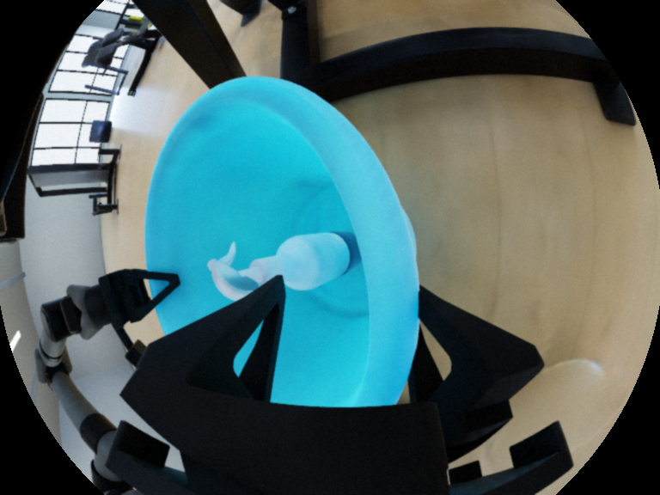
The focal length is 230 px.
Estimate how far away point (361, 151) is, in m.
0.08
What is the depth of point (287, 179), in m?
0.33
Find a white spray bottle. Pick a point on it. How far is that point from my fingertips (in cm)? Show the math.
Where the fingertips would meet: pixel (341, 285), depth ≈ 11.6 cm
White spray bottle: pixel (339, 251), depth ≈ 30.1 cm
Ahead = object depth - fingertip depth = 30.1 - 11.6 = 18.5 cm
Right of the fingertips ≈ 0.7 cm
Down from the fingertips ≈ -1.4 cm
Straight-line distance = sqrt(ahead^2 + right^2 + down^2) = sqrt(18.5^2 + 0.7^2 + (-1.4)^2) = 18.6 cm
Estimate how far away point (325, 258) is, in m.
0.27
